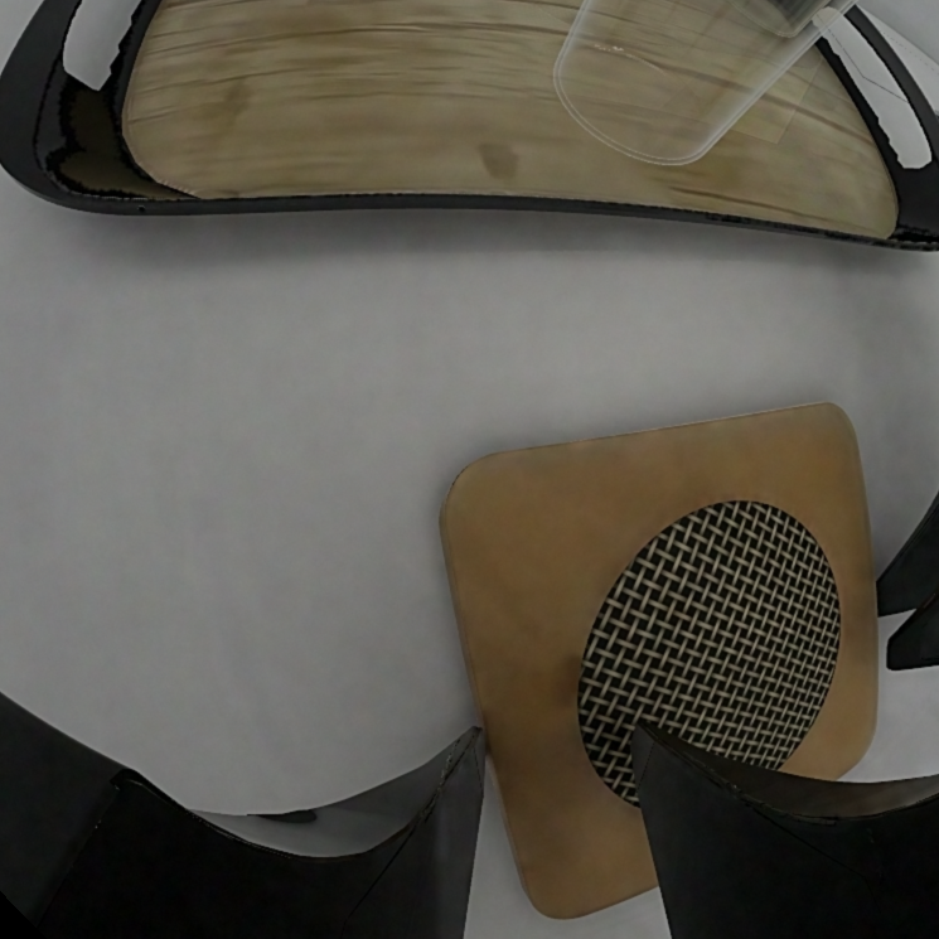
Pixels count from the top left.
- Which one's nearer to the gripper jaws — the surface at x=725, y=435 or the clear glass at x=657, y=76? Tell me briefly.
- The surface at x=725, y=435.
- How far do I need to slide sideways to line up with the surface at x=400, y=105? Tell me briefly.
- It's 4.8 centimetres left.
- What's the distance to the surface at x=460, y=604 from the camera position? Tell me briefly.
- Somewhere near 10.9 centimetres.
- how much to move the arm left or right and up or down so it lines up with the surface at x=460, y=604
Tell me briefly.
- Shift it 2.3 centimetres left and 2.6 centimetres up.
- How far above or below the gripper's pointing line is the surface at x=400, y=105 in the wrist camera image? Tell me briefly.
- Go 15.5 centimetres up.
